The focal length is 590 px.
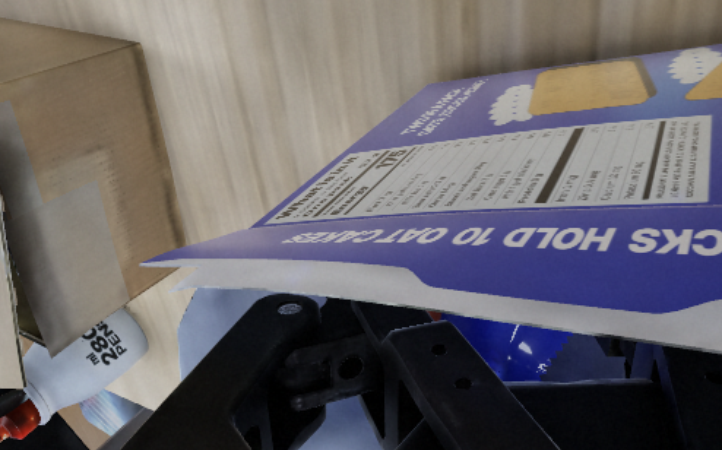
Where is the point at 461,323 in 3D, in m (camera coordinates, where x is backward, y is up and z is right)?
(-0.138, -0.023, 0.024)

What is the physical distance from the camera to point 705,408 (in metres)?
0.08

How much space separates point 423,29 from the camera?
0.26 meters

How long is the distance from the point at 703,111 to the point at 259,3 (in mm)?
219

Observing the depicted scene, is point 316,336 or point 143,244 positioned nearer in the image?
point 316,336

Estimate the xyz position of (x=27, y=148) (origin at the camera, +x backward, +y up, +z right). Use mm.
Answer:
(-308, 39, -171)

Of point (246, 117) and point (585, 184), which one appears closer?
point (585, 184)

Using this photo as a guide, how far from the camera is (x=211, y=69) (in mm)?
334

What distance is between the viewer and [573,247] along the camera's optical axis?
0.10 meters

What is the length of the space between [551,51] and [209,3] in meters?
0.18

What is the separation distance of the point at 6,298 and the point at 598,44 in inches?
11.70

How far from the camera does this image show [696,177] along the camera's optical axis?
11.2 cm

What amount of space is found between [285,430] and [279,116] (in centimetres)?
23.2

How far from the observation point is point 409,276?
0.10 m

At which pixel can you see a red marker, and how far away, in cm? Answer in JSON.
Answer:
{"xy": [21, 422], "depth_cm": 45.4}

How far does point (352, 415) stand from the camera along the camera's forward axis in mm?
167

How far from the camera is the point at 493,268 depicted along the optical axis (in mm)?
95

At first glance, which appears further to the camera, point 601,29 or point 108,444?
point 108,444
